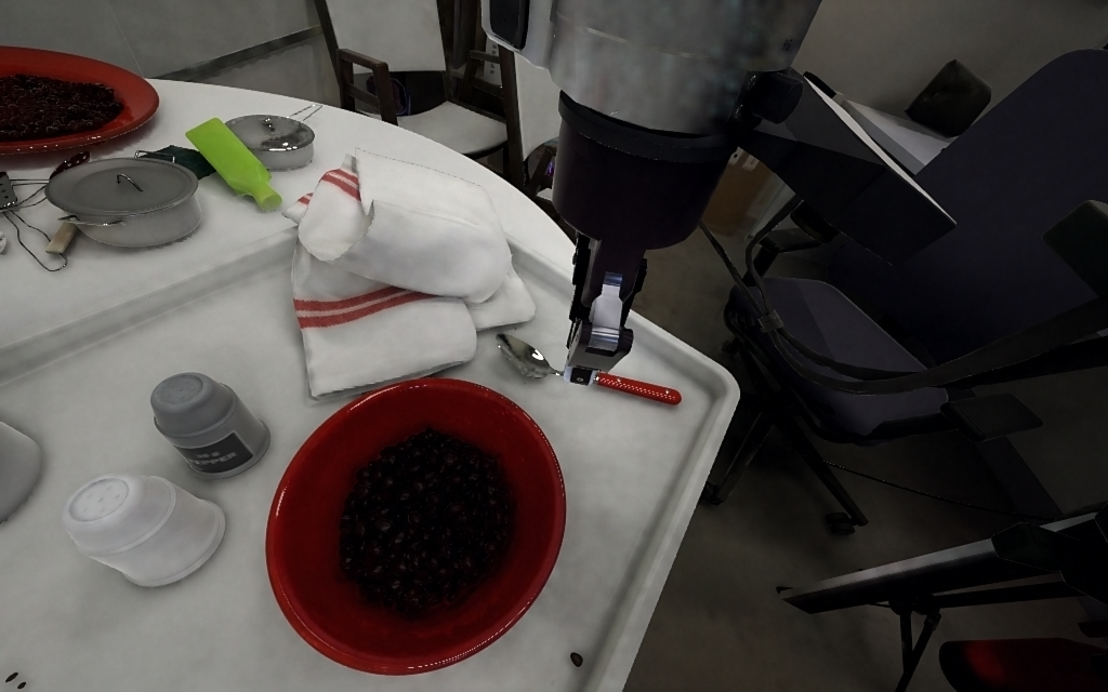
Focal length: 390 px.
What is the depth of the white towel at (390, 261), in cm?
35.8
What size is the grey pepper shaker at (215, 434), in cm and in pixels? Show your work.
True size ≈ 7.7 cm
Endpoints: (163, 380), (249, 469)
Size in the image = sqrt((249 - 163)^2 + (469 - 380)^2) = 124 px
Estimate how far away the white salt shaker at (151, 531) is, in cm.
19.9
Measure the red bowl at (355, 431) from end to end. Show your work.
True size ≈ 15.8 cm
Endpoints: (317, 428), (513, 625)
Size in the image = sqrt((513 - 317)^2 + (625 - 428)^2) = 278 px
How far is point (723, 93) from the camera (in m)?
0.121
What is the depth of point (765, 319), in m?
0.292
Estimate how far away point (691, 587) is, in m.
0.972
